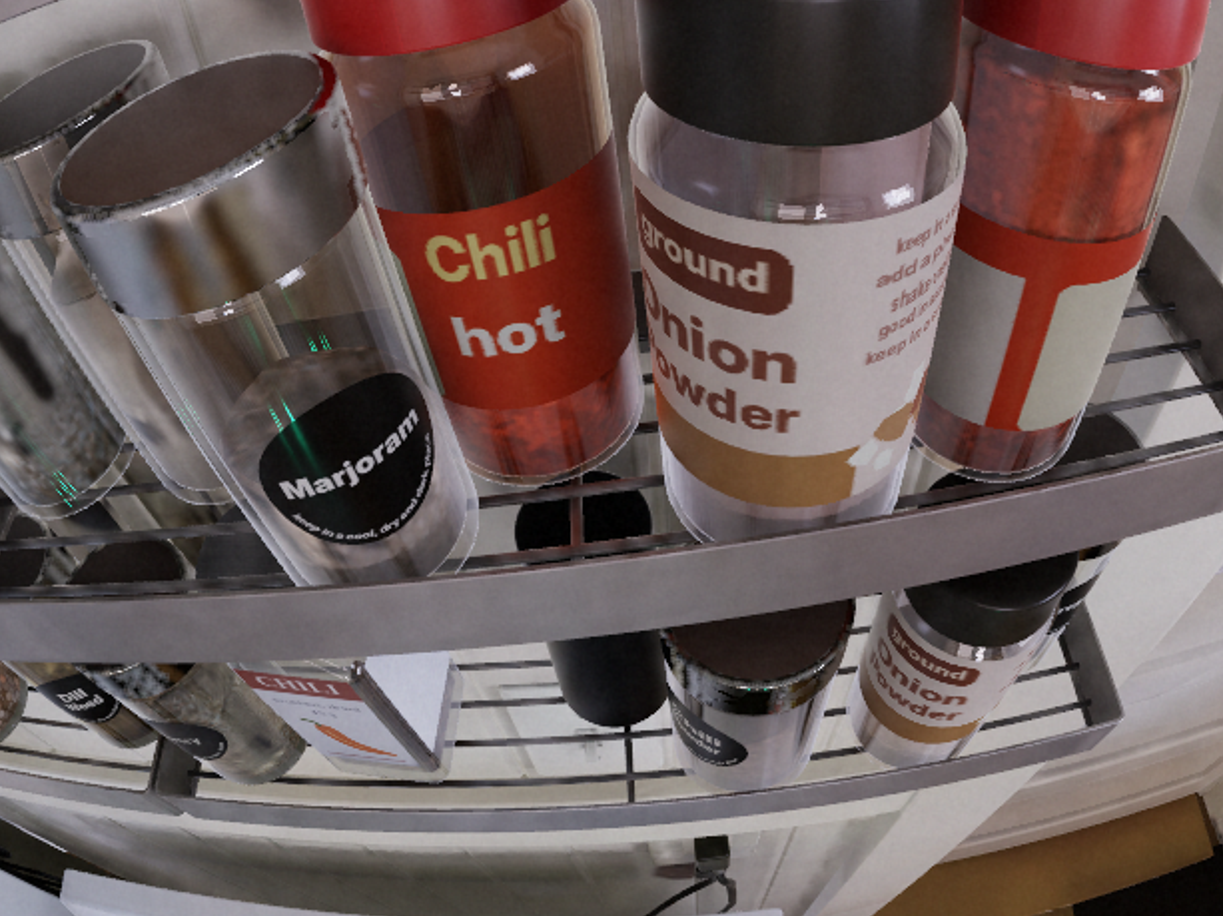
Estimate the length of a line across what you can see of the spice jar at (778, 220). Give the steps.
True span ≈ 4.2 cm
Edge pixels: (636, 222), (957, 219)
Apparent span = √((957 - 636)² + (222 - 219)²) = 321 px
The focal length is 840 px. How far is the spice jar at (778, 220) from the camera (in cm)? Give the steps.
Distance = focal length × true span / apparent span = 840 × 4.2 / 321 = 11.0 cm
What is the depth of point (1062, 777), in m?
0.966
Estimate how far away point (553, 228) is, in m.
0.126
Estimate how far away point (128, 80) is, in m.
0.114
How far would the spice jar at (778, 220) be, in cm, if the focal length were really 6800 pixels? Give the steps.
Distance = focal length × true span / apparent span = 6800 × 4.2 / 321 = 89.0 cm
